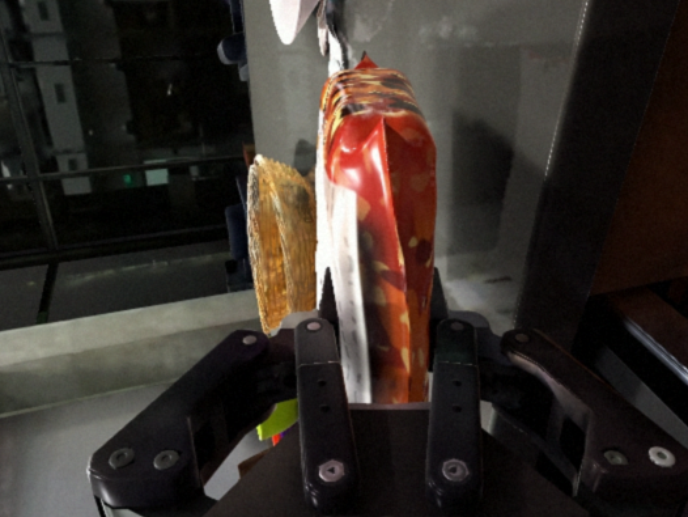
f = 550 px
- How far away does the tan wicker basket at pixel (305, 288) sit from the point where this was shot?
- ~63.9 centimetres
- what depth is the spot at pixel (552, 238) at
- ~23.8 centimetres
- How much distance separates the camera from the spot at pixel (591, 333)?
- ~31.4 centimetres
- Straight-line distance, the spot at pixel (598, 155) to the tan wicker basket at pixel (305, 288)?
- ~45.1 centimetres
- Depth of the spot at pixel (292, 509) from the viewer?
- ~11.3 centimetres
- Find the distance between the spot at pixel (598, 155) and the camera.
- ~22.0 centimetres
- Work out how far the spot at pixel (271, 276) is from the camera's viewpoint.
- ~60.9 centimetres
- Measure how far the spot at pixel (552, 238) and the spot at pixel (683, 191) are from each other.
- ~9.7 centimetres
